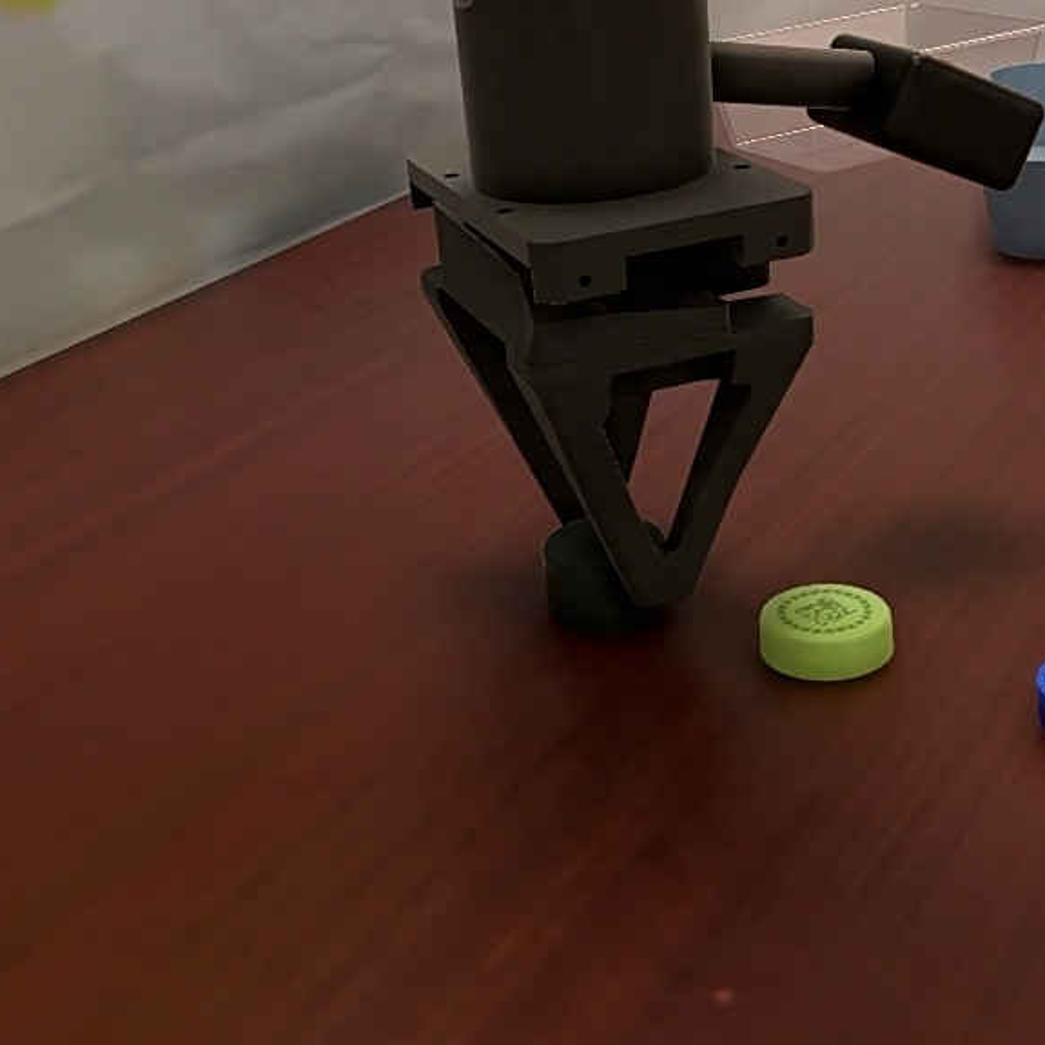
**Tell me how wide the yellow green bottle cap near (808, 650) is. Use cm.**
3.0cm

**i need the depth for the yellow green bottle cap near (808, 650)
Use cm.**
40.1cm

